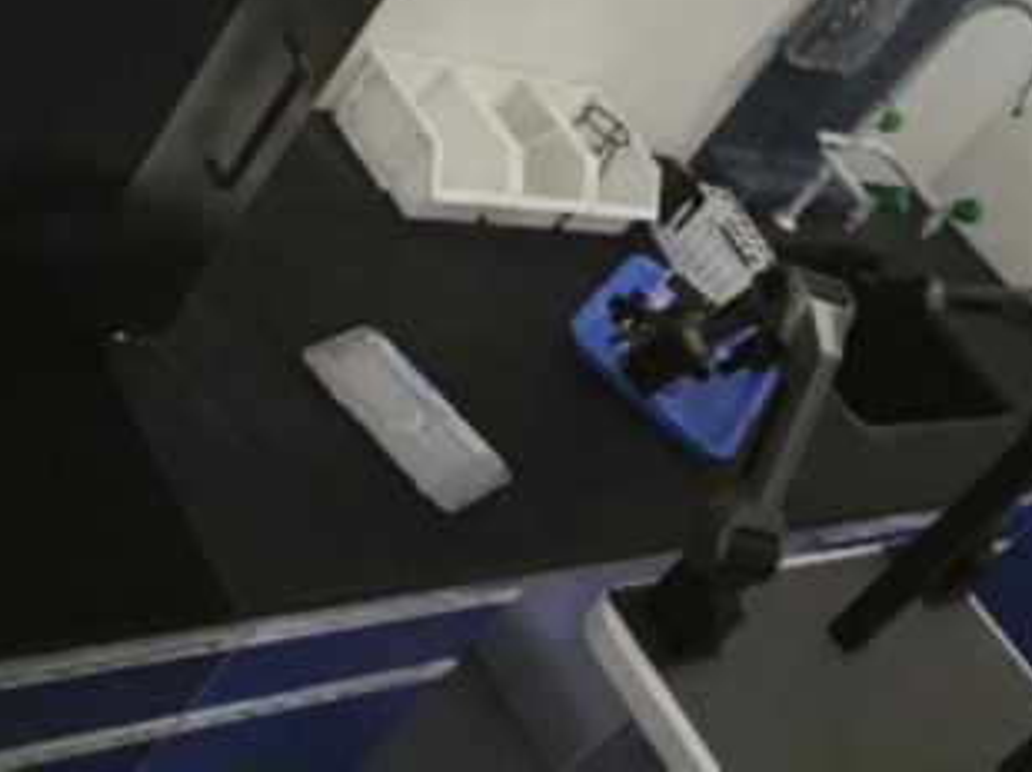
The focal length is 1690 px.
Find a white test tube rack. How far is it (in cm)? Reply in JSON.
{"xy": [710, 267], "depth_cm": 256.3}
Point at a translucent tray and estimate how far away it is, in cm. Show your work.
Position in the image: (384, 381)
Opposite edges: (335, 339), (479, 495)
Size in pixels = sqrt((479 - 335)**2 + (495 - 339)**2) = 212 px
Actual size ~ 24.5 cm
Depth = focal length * actual size / size in pixels = 1690 * 24.5 / 212 = 195.3 cm
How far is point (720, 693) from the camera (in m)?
1.859
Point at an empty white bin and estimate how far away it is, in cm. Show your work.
Position in the image: (427, 178)
Opposite edges: (369, 63), (482, 214)
Size in pixels = sqrt((482 - 369)**2 + (214 - 63)**2) = 189 px
Actual size ~ 25.4 cm
Depth = focal length * actual size / size in pixels = 1690 * 25.4 / 189 = 227.1 cm
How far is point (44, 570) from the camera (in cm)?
144.7
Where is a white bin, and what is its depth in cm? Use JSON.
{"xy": [550, 188], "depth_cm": 245.7}
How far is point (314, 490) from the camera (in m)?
1.729
